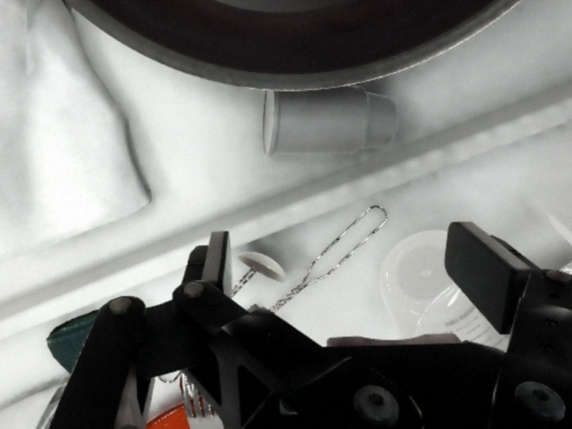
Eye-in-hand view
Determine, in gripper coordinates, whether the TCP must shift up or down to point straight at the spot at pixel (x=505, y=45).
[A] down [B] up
B
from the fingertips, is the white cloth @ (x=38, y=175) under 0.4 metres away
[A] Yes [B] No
A
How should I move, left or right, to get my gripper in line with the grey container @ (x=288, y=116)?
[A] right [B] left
B
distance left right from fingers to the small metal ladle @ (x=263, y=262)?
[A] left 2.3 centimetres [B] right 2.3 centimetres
A
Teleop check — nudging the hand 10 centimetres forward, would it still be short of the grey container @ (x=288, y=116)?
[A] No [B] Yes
A
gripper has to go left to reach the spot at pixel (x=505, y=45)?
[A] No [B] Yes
A
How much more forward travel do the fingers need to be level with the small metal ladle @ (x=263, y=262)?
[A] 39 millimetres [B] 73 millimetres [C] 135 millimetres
B
